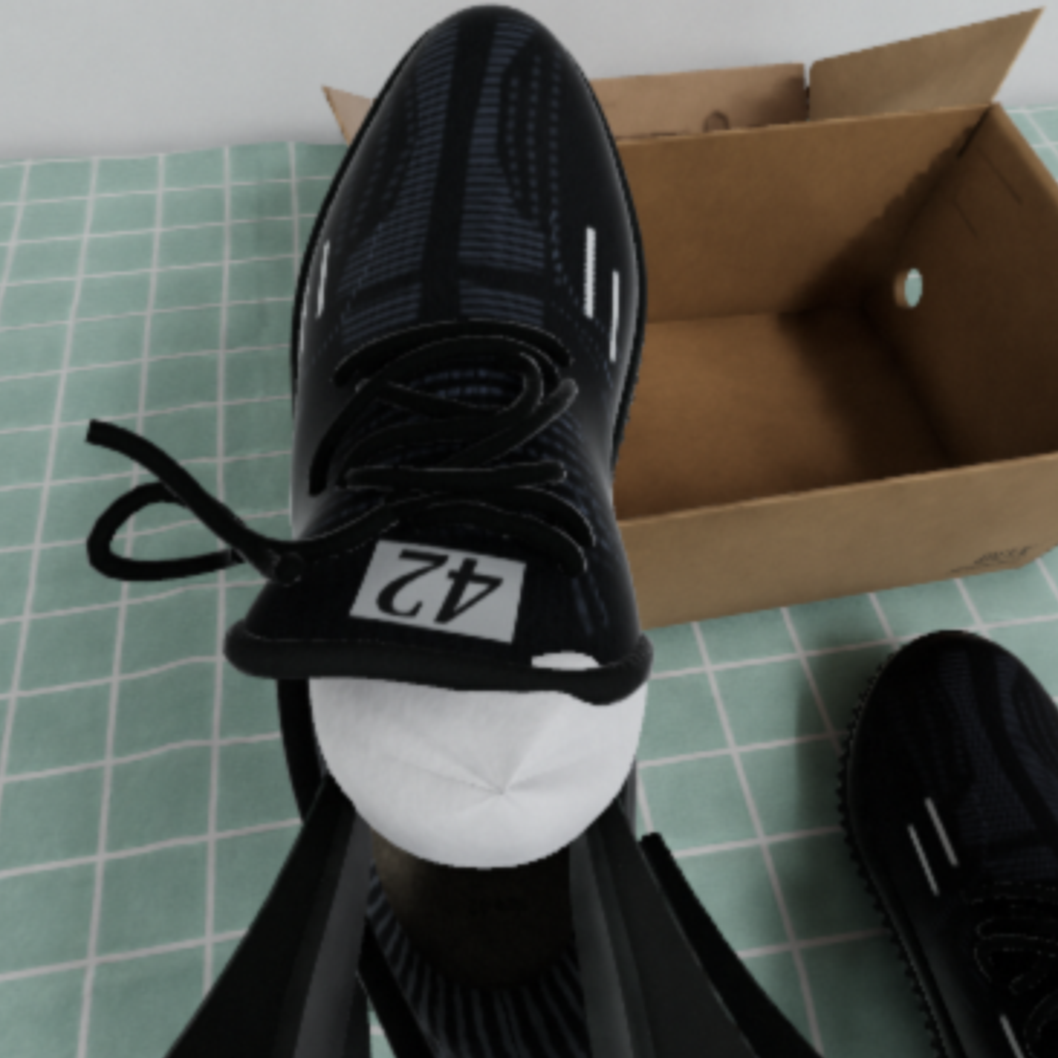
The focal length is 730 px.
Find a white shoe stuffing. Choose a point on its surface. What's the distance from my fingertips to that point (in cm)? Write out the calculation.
Where the fingertips would meet: pixel (469, 803), depth ~ 12.0 cm
White shoe stuffing: pixel (452, 793), depth ~ 9.0 cm
Forward = object depth - fingertip depth = 9.0 - 12.0 = -3.0 cm
Right of the fingertips ~ -0.2 cm
Down from the fingertips ~ -1.3 cm
Straight-line distance = sqrt(forward**2 + right**2 + down**2) = sqrt((-3.0)**2 + (-0.2)**2 + (-1.3)**2) = 3.3 cm
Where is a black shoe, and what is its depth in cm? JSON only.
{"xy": [524, 357], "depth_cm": 14.4}
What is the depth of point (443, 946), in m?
0.19
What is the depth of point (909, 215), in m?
0.42
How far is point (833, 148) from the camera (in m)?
0.38
